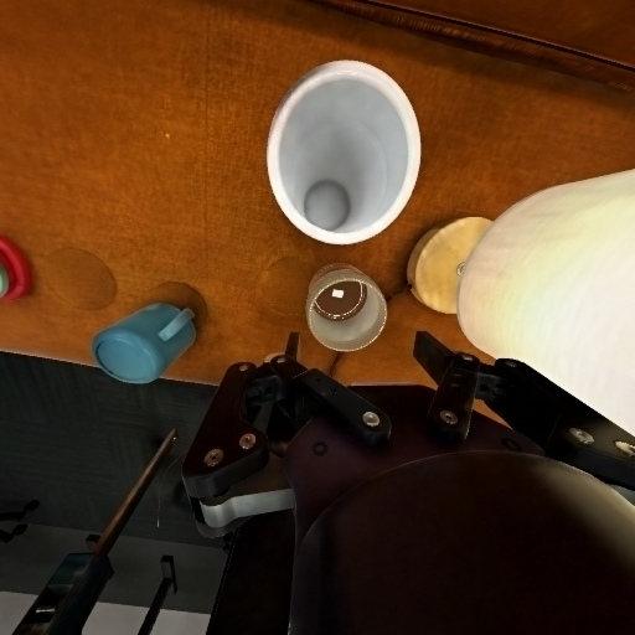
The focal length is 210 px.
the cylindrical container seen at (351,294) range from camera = 30 centimeters
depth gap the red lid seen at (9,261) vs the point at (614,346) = 19 centimeters
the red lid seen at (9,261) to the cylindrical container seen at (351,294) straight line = 46 centimeters
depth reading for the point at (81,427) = 106 centimeters
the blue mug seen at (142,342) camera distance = 24 centimeters
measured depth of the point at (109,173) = 26 centimeters
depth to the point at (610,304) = 8 centimeters
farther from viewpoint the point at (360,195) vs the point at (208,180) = the point at (208,180)
